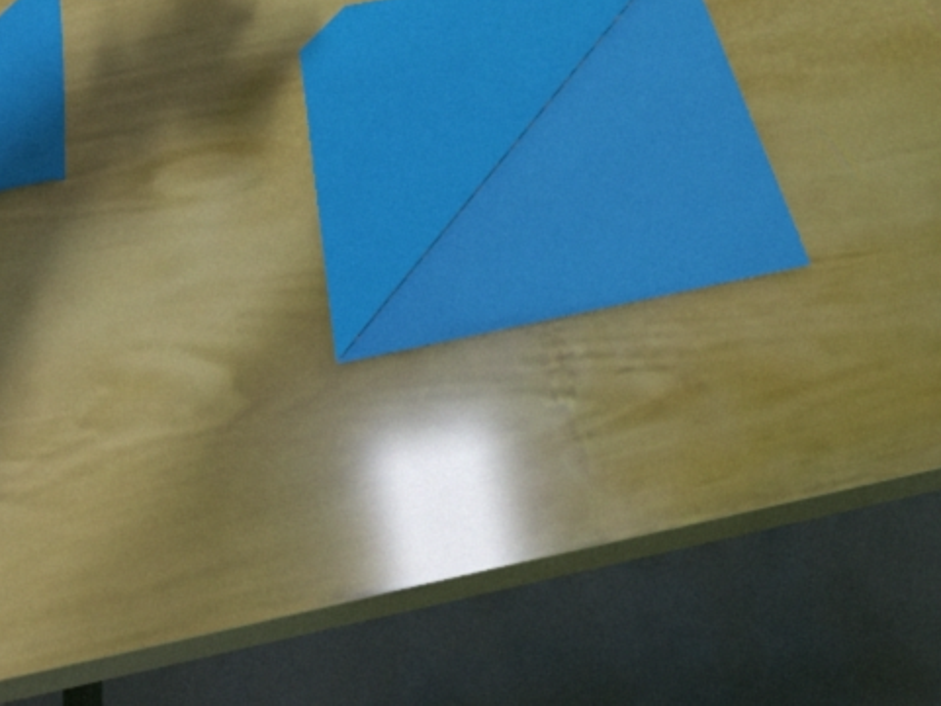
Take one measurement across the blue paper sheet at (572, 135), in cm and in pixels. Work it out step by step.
Real size ≈ 20.7 cm
Edges: (317, 189), (743, 100)
Size in pixels = √((743 − 317)² + (189 − 100)²) = 435 px
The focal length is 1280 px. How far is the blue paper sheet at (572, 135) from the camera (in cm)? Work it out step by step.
Distance = focal length × real size / size in pixels = 1280 × 20.7 / 435 = 60.9 cm
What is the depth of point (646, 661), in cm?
119.5
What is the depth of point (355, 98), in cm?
62.7
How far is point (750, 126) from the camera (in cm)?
60.3
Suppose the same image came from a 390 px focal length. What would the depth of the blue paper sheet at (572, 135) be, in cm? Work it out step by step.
Distance = focal length × real size / size in pixels = 390 × 20.7 / 435 = 18.6 cm
